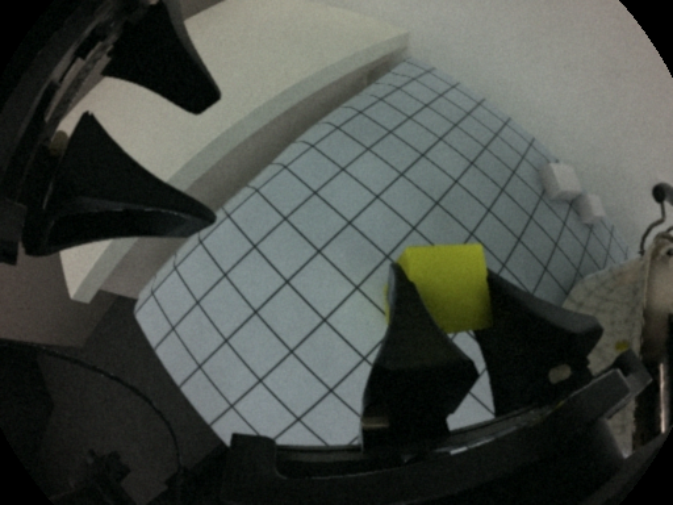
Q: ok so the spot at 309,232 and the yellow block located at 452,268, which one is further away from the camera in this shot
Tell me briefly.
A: It's the spot at 309,232.
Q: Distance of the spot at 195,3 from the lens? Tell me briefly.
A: The depth is 418 mm.
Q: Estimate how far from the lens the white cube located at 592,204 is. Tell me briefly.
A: Depth: 211 mm.
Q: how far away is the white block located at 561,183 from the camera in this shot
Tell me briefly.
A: Maybe 219 mm.
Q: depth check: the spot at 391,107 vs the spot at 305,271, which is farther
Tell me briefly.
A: The spot at 391,107 is farther.
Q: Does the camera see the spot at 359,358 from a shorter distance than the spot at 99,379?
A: yes
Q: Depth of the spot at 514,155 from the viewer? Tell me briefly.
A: I'd say 262 mm.
